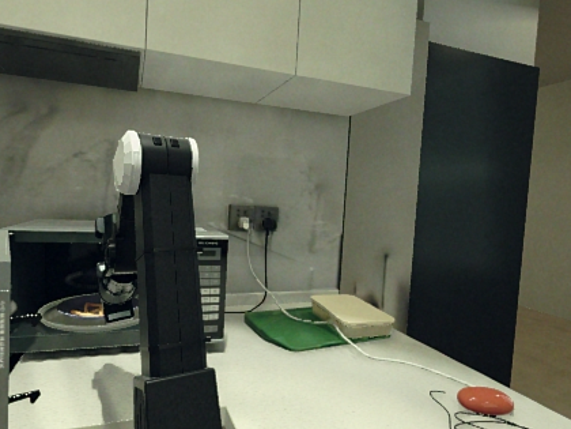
(1) What is the distance between the camera and point <181, 267>? Round it.
Solution: Around 34 cm
(2) As seen in the photo, which lies farther from the camera: the red mouse at <498, 403> or the cream box at <336, 307>?
Solution: The cream box
(3) Is the green cutting board at <305, 339> in excess of 200 cm from the lens?
Solution: Nope
(4) does point <268, 89> sit closer to the lens than point <348, 195> does
Solution: Yep
(5) If you stretched a string from the cream box at <336, 307> straight to the red mouse at <498, 403>, how long would it be? Round it.
Solution: Around 49 cm
(6) Find the real distance, not the image one, between point <348, 195> and the green cutting board at <305, 339>. Round it.
Solution: Around 112 cm
